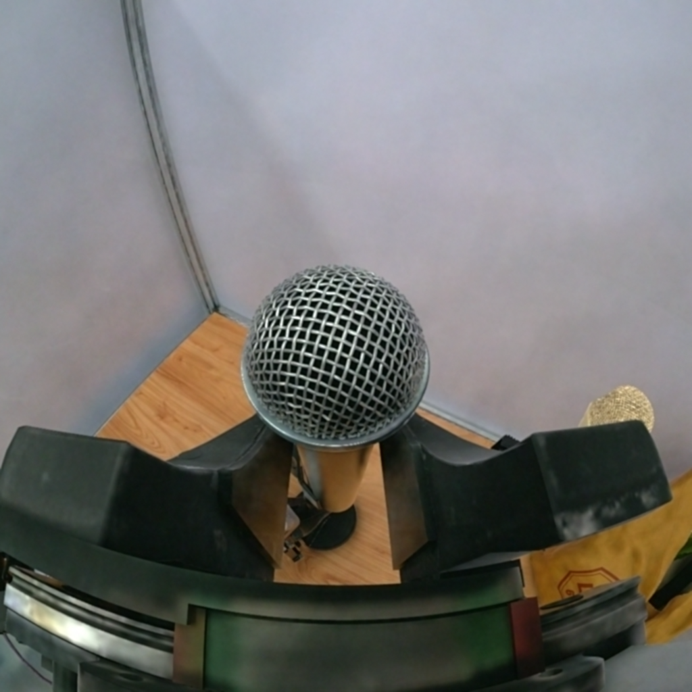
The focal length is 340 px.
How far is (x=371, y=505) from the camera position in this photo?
520 millimetres

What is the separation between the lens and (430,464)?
0.072 meters

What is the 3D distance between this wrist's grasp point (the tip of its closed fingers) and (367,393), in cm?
6.8

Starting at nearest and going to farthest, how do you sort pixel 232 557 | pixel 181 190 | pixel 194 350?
pixel 232 557 < pixel 181 190 < pixel 194 350

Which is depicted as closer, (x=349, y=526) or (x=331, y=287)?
(x=331, y=287)

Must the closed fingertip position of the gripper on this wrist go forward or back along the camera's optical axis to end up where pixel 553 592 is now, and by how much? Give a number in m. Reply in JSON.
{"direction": "forward", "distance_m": 0.213}

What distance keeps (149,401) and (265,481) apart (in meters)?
0.697

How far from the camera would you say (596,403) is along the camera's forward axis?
193 millimetres

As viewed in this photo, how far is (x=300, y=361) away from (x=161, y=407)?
69.5 centimetres

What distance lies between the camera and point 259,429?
93 millimetres

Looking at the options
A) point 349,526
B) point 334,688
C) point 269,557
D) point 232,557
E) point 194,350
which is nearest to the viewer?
point 334,688

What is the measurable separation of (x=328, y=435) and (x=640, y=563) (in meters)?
0.486

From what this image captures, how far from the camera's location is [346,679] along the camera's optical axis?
18 mm

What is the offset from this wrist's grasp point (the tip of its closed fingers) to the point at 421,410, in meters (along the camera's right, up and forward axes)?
(0.147, -0.104, 0.494)

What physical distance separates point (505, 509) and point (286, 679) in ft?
0.106

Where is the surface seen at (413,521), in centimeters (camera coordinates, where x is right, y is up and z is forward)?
(1.7, -4.4, 7.7)

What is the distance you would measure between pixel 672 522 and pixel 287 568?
0.562 m

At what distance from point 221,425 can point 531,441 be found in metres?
0.654

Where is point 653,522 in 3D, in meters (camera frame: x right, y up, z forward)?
(0.404, -0.232, 0.280)

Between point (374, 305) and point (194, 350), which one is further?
point (194, 350)

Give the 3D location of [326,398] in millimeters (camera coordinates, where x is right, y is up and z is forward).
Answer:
(-4, -11, 71)

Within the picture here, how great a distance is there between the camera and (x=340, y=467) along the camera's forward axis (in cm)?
12.9

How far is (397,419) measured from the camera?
8.4 centimetres

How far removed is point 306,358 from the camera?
7.2 cm

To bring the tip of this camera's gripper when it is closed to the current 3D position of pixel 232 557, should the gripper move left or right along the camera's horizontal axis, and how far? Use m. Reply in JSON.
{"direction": "left", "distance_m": 0.020}

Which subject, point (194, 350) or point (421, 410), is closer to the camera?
point (421, 410)

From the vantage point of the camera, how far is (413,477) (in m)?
0.078
